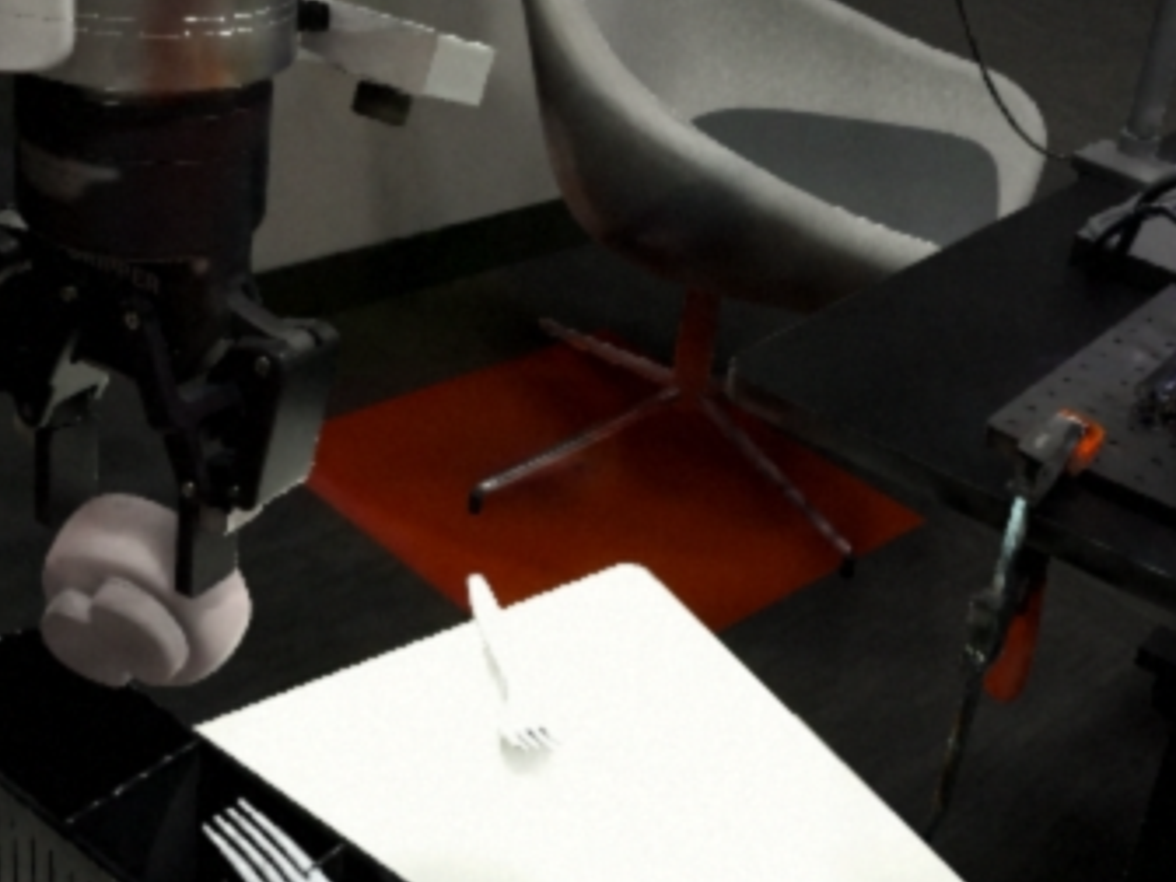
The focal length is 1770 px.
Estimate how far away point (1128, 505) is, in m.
0.931
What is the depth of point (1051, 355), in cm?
109.6
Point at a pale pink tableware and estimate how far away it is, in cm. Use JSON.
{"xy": [145, 614], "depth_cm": 57.8}
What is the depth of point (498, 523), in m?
2.144
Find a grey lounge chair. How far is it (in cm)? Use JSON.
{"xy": [841, 113], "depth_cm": 243.0}
